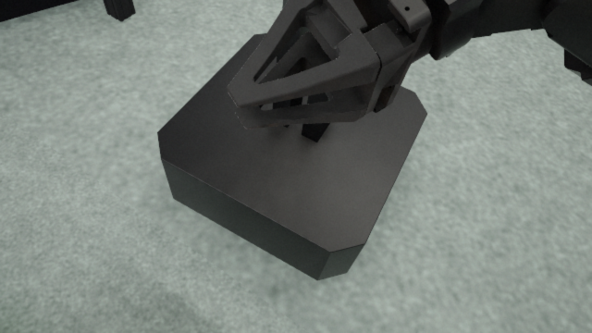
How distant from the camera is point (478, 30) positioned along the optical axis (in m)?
0.277

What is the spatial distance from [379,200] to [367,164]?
11.0 cm

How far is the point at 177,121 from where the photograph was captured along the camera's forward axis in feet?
3.563

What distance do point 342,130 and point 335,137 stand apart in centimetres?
3.3

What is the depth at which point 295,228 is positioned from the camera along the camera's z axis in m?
0.949

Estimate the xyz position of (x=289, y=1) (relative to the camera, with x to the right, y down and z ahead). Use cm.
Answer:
(-0.4, -9.2, 22.3)

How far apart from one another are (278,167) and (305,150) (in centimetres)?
9.3

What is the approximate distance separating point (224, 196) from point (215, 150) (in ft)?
0.436

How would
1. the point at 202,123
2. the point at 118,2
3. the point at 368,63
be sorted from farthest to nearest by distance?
the point at 118,2 → the point at 202,123 → the point at 368,63

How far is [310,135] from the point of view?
108.7 centimetres

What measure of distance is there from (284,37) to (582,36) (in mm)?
220

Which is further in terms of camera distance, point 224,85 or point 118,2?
point 118,2

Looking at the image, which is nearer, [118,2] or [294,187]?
[294,187]

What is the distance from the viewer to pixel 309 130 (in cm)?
107.4

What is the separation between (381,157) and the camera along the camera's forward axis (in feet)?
3.579

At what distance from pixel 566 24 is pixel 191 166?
87.2cm

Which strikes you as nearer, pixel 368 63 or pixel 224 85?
pixel 368 63

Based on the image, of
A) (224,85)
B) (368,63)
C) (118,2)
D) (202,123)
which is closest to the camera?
(368,63)

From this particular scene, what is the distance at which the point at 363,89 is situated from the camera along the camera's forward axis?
0.248 meters

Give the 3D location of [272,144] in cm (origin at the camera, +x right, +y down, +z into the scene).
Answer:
(-6.3, -5.8, 107.7)

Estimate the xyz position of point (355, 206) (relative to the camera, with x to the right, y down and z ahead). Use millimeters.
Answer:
(148, 100, 999)

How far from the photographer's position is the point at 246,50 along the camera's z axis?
49.89 inches

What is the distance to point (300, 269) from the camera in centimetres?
110.3
